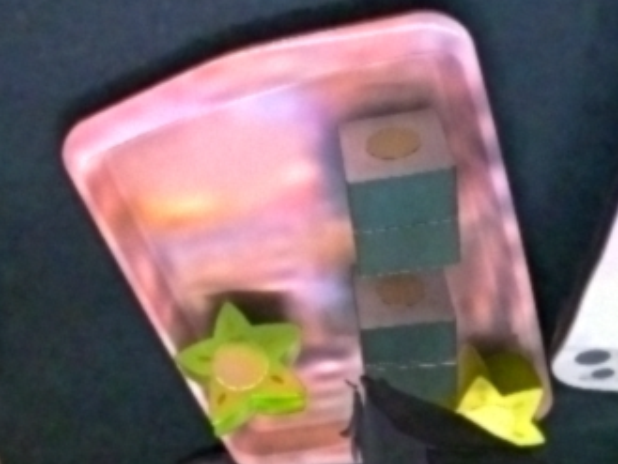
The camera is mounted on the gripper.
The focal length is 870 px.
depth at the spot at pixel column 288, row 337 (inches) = 13.9
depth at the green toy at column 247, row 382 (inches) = 13.5
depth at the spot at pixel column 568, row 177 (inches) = 13.5
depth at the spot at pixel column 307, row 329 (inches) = 15.1
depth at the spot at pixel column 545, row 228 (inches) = 14.1
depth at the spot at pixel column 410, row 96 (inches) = 12.3
